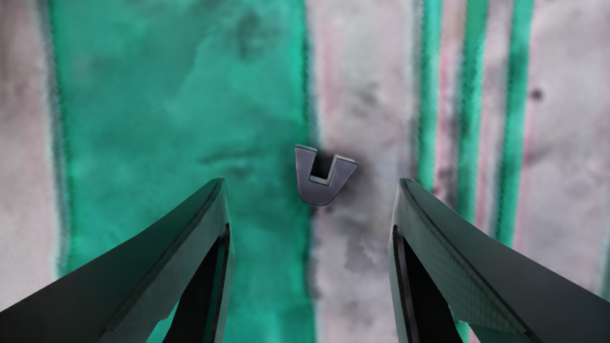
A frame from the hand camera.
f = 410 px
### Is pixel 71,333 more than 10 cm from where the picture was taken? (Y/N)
N

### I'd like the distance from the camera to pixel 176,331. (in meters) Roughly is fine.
Around 0.09 m

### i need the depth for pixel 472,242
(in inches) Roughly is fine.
Around 3 in

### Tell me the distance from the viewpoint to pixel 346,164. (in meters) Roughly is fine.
Around 0.11 m

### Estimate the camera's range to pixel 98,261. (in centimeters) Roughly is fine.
Around 6 cm

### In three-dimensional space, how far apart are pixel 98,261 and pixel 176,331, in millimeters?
Around 34 mm

